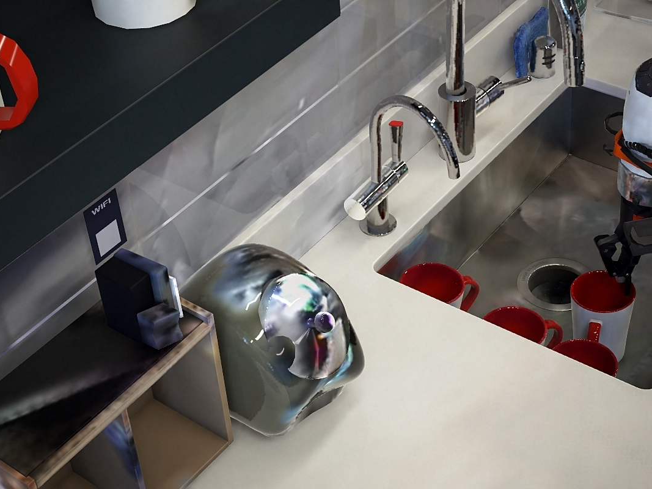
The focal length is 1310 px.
1. hey which is further back, the faucet seen at (571, 21) or the tap handle seen at (492, 92)
Format: JSON
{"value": "tap handle"}
2. Order the point at (615, 132) and the point at (63, 11) by distance to the camera: which is closest? Format: JSON
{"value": "point at (63, 11)"}
3. From this vantage point, how far off is the black napkin box seen at (129, 312), in feet? Format: JSON
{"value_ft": 4.5}
4. Along the viewing direction, how far away is the point at (619, 431), in feet? Format: JSON
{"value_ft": 4.9}
